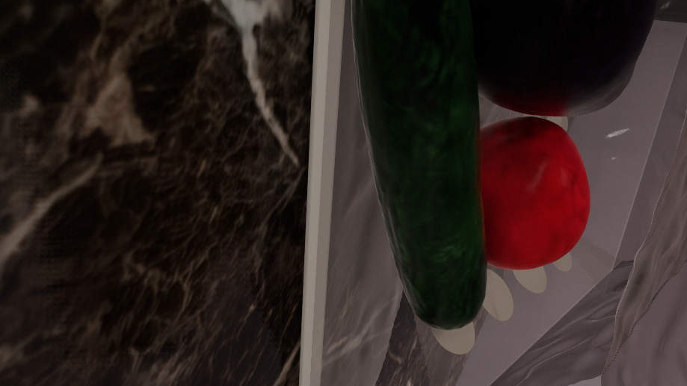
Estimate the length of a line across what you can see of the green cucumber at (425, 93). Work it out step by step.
Real span ~ 3.5 cm
Opposite edges: (358, 100), (477, 89)
Apparent span = sqrt((477 - 358)**2 + (100 - 89)**2) = 120 px
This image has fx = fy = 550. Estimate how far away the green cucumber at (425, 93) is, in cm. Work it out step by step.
Distance = focal length * real span / apparent span = 550 * 3.5 / 120 = 16.0 cm
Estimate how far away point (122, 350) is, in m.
0.126
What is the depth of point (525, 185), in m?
0.214
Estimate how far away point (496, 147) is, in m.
0.222
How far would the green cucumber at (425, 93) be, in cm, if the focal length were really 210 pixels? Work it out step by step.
Distance = focal length * real span / apparent span = 210 * 3.5 / 120 = 6.1 cm
